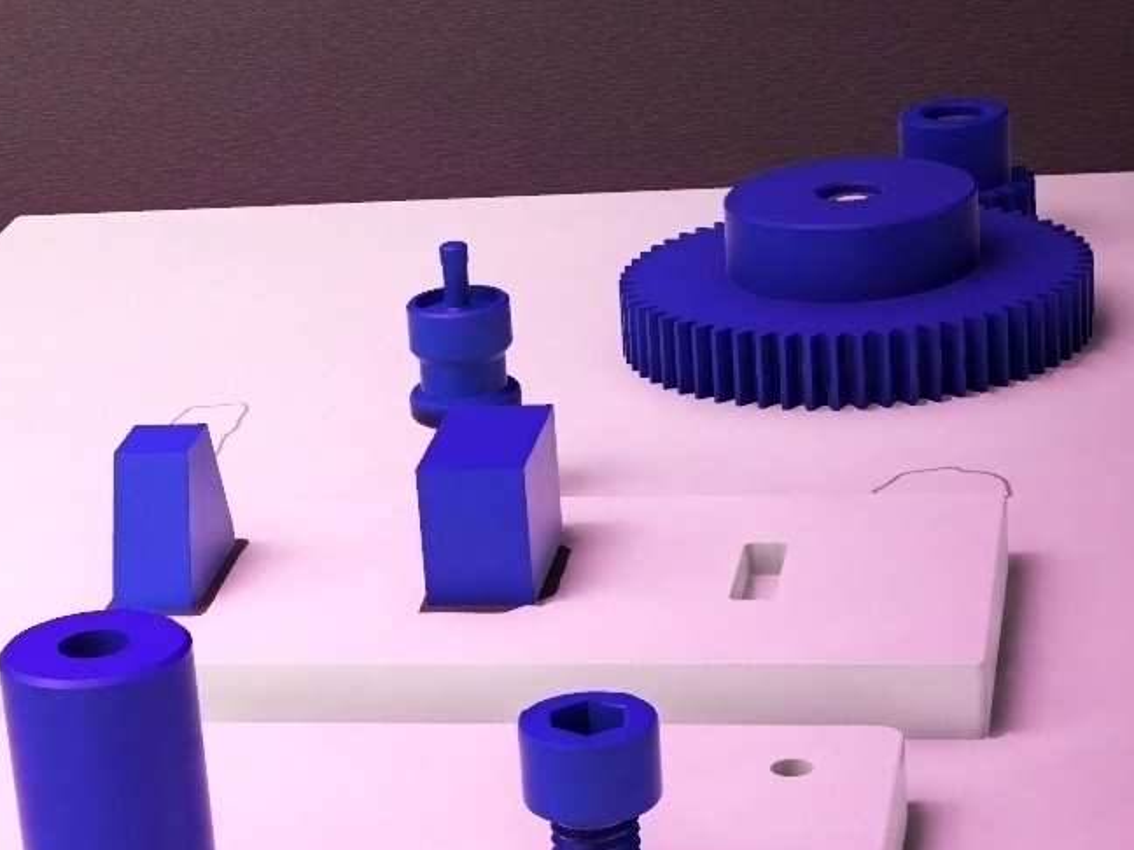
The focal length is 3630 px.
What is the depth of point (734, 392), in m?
0.47
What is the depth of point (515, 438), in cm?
39.8
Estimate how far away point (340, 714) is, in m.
0.39
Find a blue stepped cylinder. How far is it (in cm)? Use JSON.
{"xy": [457, 355], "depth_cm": 43.8}
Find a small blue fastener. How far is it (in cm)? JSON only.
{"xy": [616, 754], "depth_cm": 31.5}
